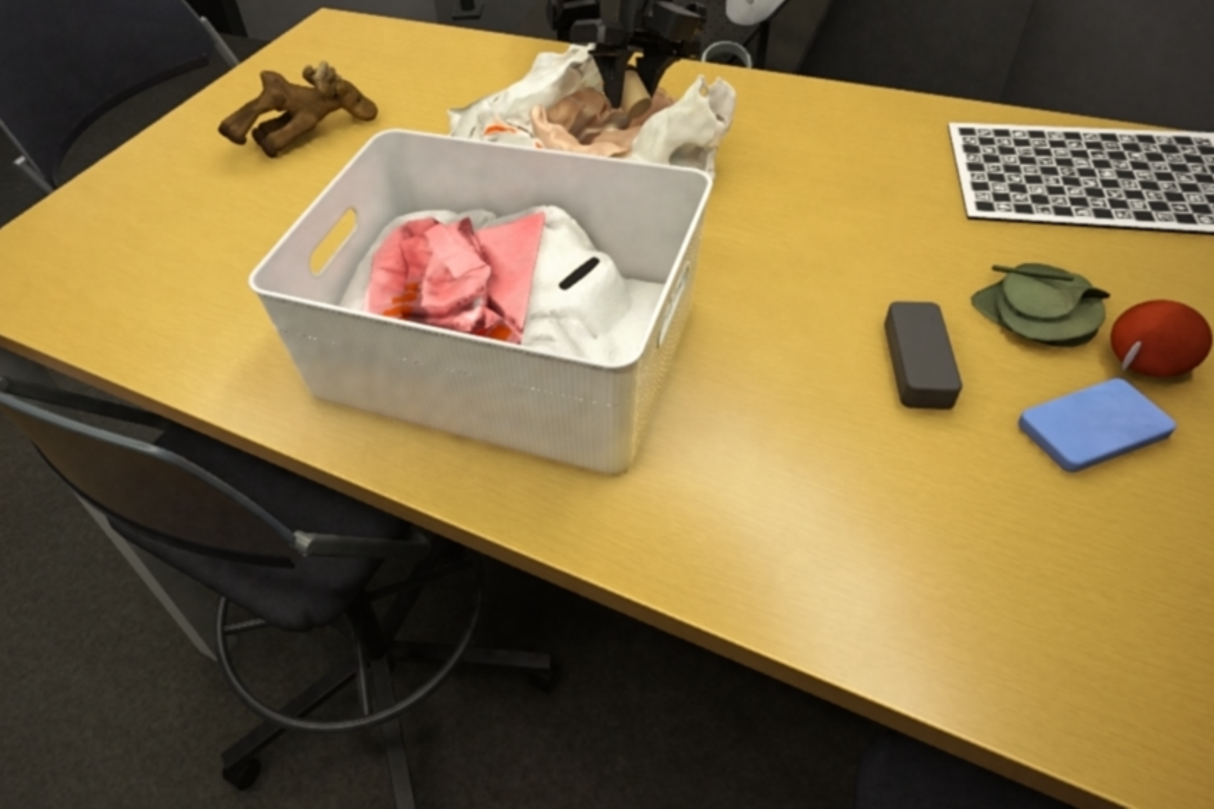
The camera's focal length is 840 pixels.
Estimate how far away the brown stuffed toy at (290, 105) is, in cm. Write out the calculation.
True size ≈ 20.7 cm
Edges: (219, 132), (350, 83)
Apparent size = √((350 − 219)² + (132 − 83)²) = 140 px
Distance = focal length × true size ÷ apparent size = 840 × 20.7 ÷ 140 = 124.2 cm
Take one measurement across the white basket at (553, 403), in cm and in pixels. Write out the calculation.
True size ≈ 40.8 cm
Edges: (289, 229), (683, 329)
Apparent size = √((683 − 289)² + (329 − 229)²) = 406 px
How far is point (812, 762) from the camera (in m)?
1.54
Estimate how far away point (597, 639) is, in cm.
174.3
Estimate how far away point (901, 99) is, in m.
1.21
